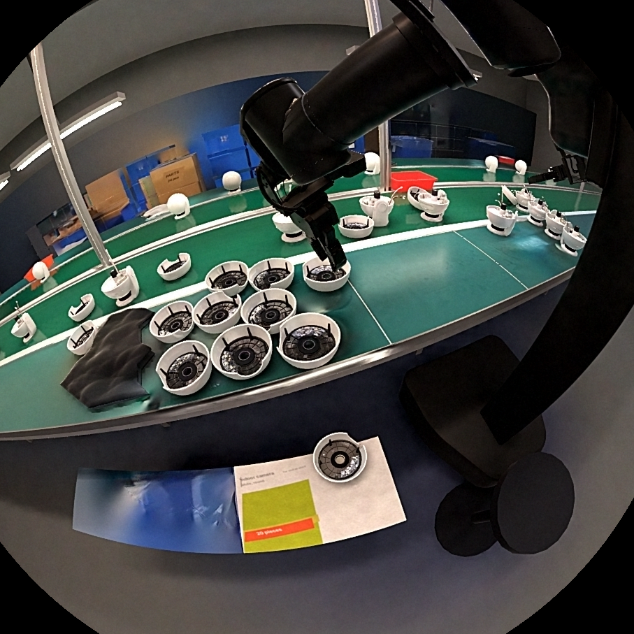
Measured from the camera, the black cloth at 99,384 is forty-two centimetres away.
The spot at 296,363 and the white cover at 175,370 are twenty-five centimetres apart.
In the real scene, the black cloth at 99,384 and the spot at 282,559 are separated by ninety centimetres, point to point.
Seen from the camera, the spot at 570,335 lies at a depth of forty centimetres.
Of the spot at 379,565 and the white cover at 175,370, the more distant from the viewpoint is the spot at 379,565.
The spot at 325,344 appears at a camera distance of forty-nine centimetres.
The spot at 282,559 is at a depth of sixty-nine centimetres.
